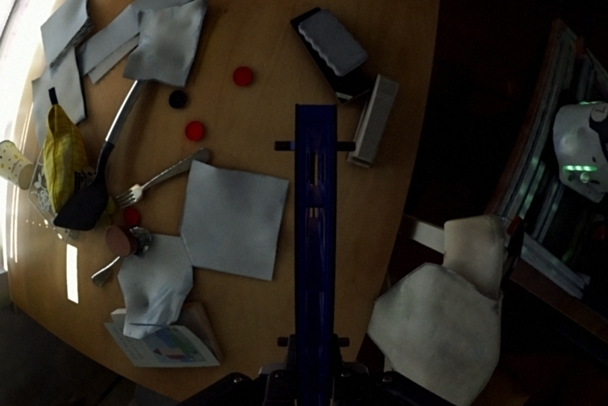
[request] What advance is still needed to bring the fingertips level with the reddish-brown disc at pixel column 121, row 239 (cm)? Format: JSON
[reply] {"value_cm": 26}
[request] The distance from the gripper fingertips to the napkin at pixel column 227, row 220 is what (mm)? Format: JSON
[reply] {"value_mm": 317}
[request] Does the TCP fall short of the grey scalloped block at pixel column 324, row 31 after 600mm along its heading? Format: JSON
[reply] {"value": false}
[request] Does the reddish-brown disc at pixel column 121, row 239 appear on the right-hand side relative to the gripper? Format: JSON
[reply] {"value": false}
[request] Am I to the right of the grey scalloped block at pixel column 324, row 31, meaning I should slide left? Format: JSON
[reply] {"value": false}
